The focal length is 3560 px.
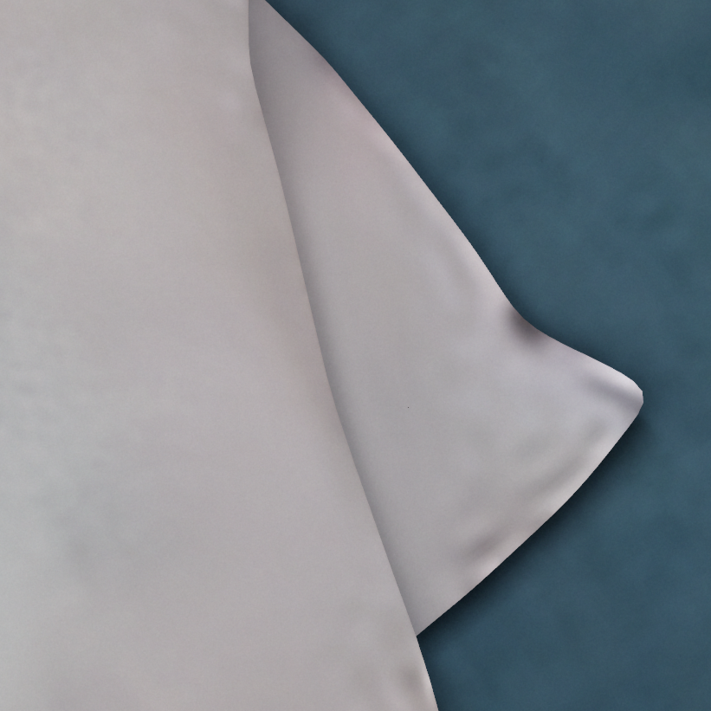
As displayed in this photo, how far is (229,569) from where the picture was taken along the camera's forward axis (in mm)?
438

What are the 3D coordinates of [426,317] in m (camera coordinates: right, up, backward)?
(0.010, 0.005, -0.481)

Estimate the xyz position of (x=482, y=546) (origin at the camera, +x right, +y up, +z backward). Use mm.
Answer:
(17, -25, -467)

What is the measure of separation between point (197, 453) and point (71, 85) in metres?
0.051

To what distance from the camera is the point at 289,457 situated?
17.73 inches

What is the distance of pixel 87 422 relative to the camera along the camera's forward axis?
0.442 metres

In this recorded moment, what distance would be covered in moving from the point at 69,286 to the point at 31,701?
0.194 ft

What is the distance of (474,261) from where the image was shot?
0.486m

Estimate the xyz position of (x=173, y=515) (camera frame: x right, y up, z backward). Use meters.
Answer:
(-0.022, -0.020, -0.439)

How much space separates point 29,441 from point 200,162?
4.7 centimetres

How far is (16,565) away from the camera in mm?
427

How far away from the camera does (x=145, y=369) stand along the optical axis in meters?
0.449

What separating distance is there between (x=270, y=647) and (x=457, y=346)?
0.209 ft

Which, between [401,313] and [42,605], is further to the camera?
[401,313]

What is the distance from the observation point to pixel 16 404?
440 millimetres

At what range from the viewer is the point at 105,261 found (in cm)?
45.2

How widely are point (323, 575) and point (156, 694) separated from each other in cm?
3.0

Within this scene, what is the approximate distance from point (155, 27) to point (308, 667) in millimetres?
87

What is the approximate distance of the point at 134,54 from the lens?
1.508 ft

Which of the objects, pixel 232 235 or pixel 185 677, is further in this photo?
pixel 232 235
